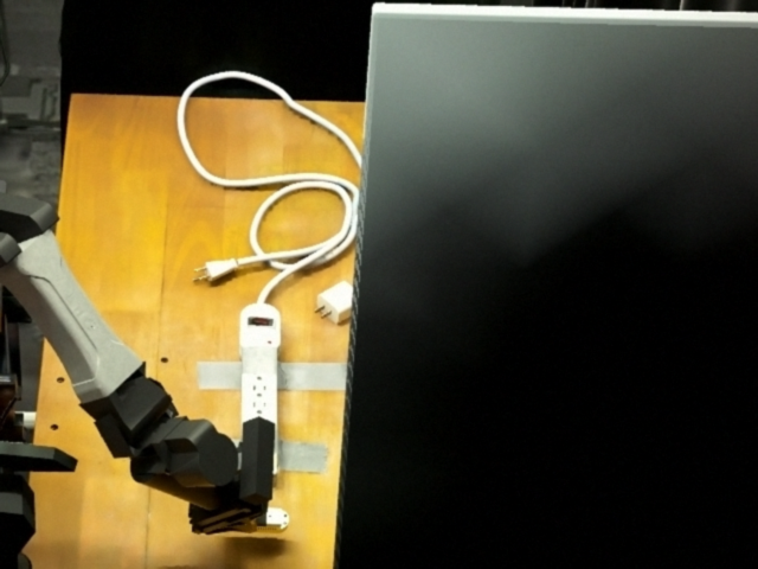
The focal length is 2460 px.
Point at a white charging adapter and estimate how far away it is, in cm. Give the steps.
Location: (329, 301)
Edges: (331, 321), (336, 284)
Apparent size = √((336 - 331)² + (321 - 284)²) = 37 px
Actual size ≈ 4.8 cm
Distance = focal length × actual size / apparent size = 2460 × 4.8 / 37 = 319.1 cm
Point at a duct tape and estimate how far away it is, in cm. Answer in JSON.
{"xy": [300, 371], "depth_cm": 305.3}
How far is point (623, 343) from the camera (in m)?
1.82
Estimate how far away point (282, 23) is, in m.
3.40
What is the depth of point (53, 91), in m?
4.60
